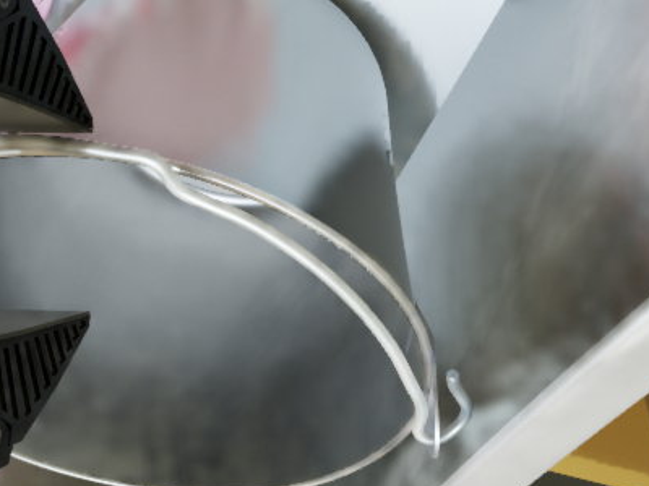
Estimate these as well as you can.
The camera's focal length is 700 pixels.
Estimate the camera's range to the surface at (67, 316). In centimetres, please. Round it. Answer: 19 centimetres
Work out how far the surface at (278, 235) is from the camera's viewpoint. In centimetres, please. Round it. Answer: 20 centimetres
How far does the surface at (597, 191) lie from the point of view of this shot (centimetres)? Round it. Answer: 22 centimetres
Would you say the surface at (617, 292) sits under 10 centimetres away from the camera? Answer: no
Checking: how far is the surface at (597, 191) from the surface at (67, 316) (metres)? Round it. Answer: 0.16 metres
